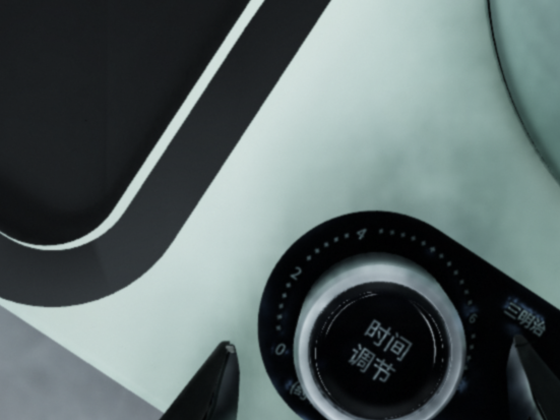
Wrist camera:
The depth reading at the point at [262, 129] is 13.3 cm.
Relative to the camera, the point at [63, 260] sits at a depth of 13.9 cm.
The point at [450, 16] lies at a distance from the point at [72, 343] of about 11.0 cm.
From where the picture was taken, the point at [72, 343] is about 13.9 cm away.
